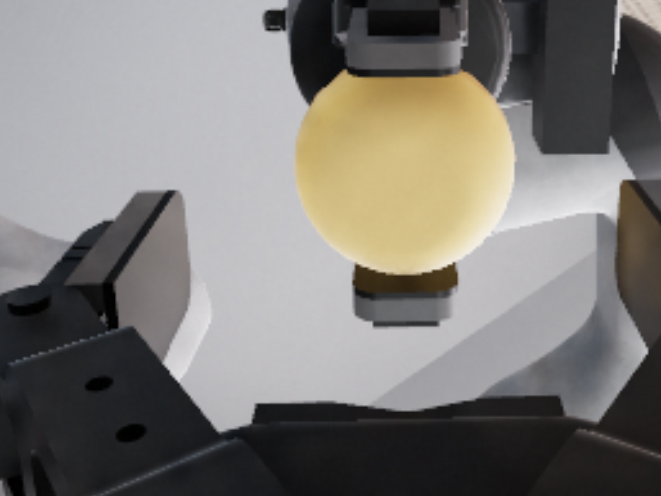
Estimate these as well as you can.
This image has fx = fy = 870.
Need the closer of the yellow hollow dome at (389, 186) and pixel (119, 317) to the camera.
Pixel (119, 317).
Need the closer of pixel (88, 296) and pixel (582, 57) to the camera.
Pixel (88, 296).
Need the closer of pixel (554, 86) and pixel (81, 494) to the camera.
Pixel (81, 494).
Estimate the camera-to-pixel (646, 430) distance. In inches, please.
Approx. 2.9 inches.
